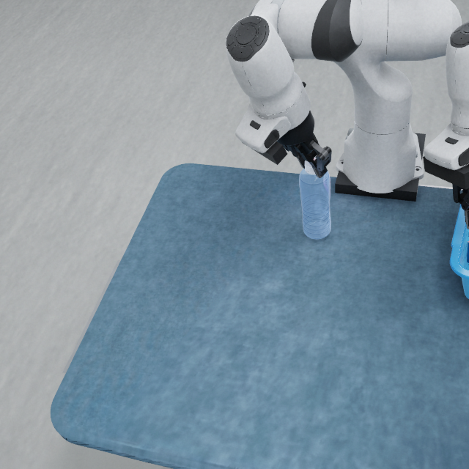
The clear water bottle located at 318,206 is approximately 0.05 m in width.
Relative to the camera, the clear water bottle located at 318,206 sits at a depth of 1.23 m.
